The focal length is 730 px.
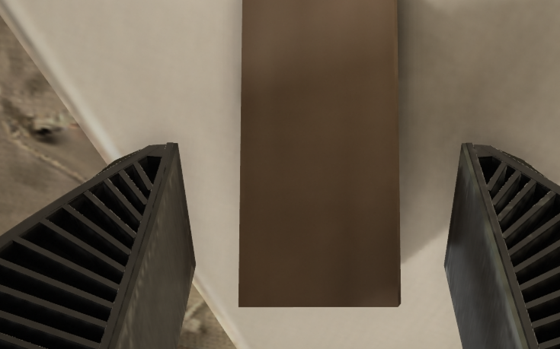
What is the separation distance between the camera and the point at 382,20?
0.111 meters

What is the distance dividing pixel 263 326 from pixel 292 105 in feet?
0.239

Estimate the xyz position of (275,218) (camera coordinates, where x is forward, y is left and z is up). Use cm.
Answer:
(10.9, 0.1, -0.7)

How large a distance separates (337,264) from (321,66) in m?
0.030

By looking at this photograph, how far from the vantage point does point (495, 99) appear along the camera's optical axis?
126 mm

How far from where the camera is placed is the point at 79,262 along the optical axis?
0.322 feet

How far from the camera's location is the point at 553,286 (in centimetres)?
8.9

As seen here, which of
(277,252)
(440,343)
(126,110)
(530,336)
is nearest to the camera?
(530,336)

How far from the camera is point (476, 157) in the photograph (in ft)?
0.360

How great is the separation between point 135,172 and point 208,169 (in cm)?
2.9

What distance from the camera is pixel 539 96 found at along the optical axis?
12.5cm

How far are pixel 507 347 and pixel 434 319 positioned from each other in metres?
0.080

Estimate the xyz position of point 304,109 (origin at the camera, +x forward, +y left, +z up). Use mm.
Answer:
(110, -4, 10)

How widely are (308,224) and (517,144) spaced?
0.048m

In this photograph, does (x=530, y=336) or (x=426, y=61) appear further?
(x=426, y=61)

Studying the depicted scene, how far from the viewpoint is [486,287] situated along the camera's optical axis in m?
0.096

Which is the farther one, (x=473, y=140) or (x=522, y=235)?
(x=473, y=140)

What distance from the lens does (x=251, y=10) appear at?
11.2cm

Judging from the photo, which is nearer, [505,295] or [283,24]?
[505,295]

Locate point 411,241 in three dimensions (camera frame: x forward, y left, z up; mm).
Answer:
(149, -27, -14)

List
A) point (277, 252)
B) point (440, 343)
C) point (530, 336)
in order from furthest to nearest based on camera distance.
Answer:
point (440, 343), point (277, 252), point (530, 336)

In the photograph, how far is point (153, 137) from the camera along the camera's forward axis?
0.134 metres
